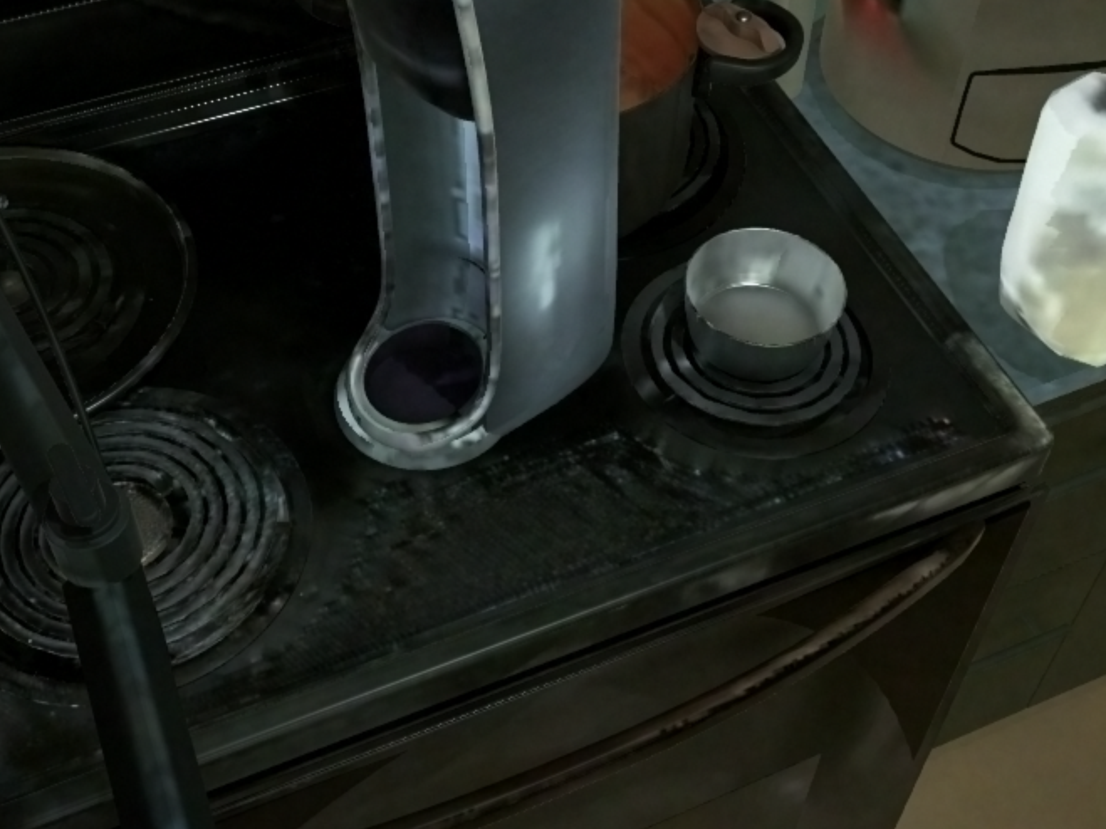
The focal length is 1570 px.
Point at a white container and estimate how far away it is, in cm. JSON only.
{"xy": [1064, 297], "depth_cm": 108.1}
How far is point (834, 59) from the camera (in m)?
1.280
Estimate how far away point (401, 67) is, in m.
0.840
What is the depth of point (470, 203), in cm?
98.4
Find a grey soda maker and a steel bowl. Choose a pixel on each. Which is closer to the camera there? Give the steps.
Grey soda maker: pixel (537, 84), depth ≈ 84.0 cm
Steel bowl: pixel (792, 311), depth ≈ 110.9 cm
Depths: 84.0 < 110.9
Closer to the camera: grey soda maker
